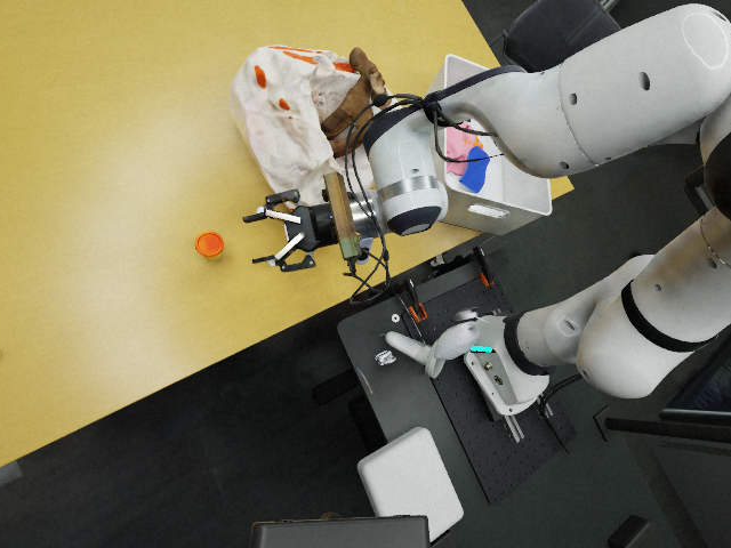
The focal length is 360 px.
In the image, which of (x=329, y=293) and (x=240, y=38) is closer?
(x=329, y=293)

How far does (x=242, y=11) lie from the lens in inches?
35.80

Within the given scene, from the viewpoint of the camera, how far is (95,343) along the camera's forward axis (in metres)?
0.621

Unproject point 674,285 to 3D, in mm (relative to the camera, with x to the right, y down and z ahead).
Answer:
(365, 14, 418)

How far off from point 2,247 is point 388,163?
65.3 cm

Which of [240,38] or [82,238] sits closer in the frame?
[82,238]

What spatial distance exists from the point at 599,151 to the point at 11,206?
34.62 inches

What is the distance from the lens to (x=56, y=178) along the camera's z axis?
672mm

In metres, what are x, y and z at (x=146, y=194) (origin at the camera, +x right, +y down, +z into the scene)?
(-0.422, -0.154, 0.714)

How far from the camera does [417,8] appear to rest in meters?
1.129

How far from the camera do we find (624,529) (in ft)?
2.812

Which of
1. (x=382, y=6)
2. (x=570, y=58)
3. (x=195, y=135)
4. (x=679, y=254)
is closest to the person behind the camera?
(x=570, y=58)

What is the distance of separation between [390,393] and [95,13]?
102.6 cm

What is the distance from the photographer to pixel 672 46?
0.889 ft

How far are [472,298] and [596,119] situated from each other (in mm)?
629

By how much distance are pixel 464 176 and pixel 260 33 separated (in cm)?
62.4

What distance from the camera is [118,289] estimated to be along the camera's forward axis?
25.73 inches

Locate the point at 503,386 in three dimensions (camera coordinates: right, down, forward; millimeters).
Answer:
(298, 242, 774)

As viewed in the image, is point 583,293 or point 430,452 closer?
point 583,293

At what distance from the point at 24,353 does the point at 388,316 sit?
0.642 metres

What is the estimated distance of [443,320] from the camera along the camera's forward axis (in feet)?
2.834

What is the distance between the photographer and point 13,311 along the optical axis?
1.962 ft

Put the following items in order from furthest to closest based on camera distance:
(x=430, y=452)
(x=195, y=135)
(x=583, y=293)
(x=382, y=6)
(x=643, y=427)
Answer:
1. (x=382, y=6)
2. (x=643, y=427)
3. (x=195, y=135)
4. (x=430, y=452)
5. (x=583, y=293)
